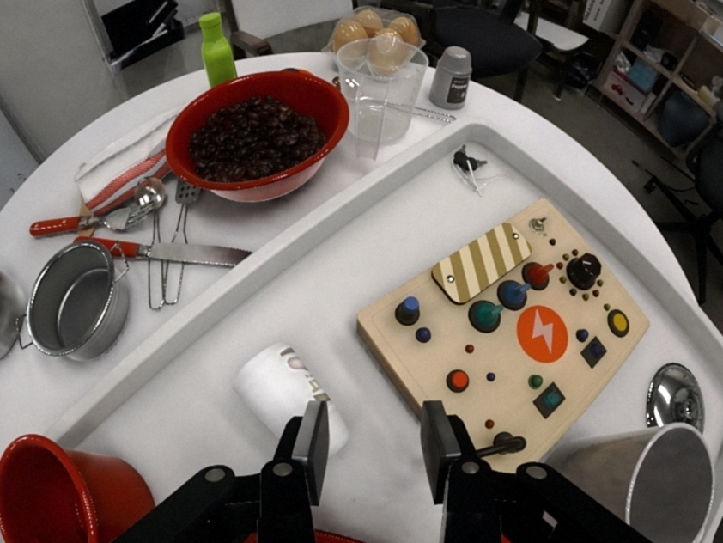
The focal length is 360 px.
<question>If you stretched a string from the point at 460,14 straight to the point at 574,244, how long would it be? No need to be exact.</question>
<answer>roughly 1.41 meters</answer>
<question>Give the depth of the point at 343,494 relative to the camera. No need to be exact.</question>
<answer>roughly 0.19 meters</answer>
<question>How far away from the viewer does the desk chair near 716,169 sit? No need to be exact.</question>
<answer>roughly 0.87 meters</answer>
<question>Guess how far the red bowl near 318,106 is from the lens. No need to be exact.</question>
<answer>roughly 0.32 meters</answer>
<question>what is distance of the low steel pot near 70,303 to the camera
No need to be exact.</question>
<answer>roughly 0.25 meters</answer>
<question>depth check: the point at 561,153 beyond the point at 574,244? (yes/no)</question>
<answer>yes</answer>
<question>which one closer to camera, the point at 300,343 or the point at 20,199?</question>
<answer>the point at 300,343</answer>
